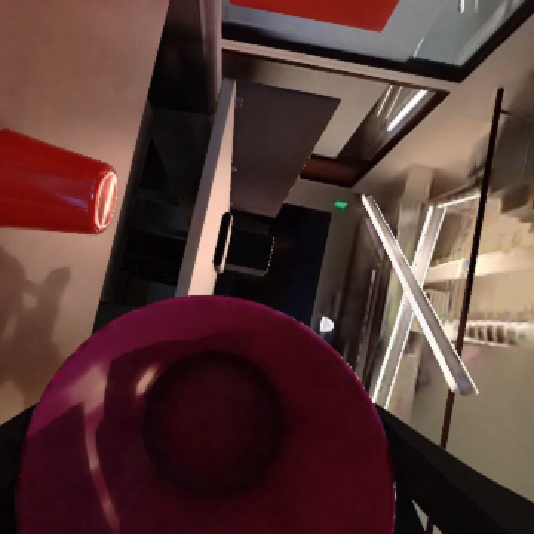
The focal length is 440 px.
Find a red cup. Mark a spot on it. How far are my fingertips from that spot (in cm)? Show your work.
Where the fingertips would meet: pixel (205, 422), depth ≈ 11.1 cm
Red cup: pixel (71, 195), depth ≈ 30.8 cm
Forward = object depth - fingertip depth = 30.8 - 11.1 = 19.7 cm
Right of the fingertips ≈ -9.7 cm
Down from the fingertips ≈ -8.9 cm
Total distance = sqrt(forward^2 + right^2 + down^2) = sqrt(19.7^2 + (-9.7)^2 + (-8.9)^2) = 23.7 cm
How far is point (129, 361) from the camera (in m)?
0.123
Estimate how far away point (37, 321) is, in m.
0.459
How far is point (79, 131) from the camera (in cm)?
46.4
